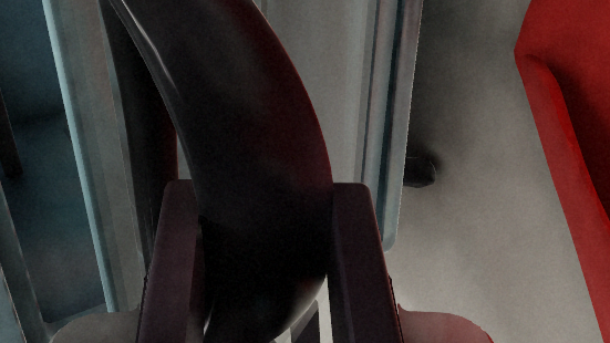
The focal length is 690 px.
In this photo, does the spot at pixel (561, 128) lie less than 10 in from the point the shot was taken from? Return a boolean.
True
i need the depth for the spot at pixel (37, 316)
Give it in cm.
23.9 cm, roughly.
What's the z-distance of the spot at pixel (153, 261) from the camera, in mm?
Maybe 98 mm.
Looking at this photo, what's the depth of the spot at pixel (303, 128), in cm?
The depth is 10.6 cm.
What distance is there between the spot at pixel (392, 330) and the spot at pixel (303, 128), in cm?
Approximately 3.4 cm.
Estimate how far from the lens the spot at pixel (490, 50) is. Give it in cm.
Roughly 26.8 cm from the viewpoint.
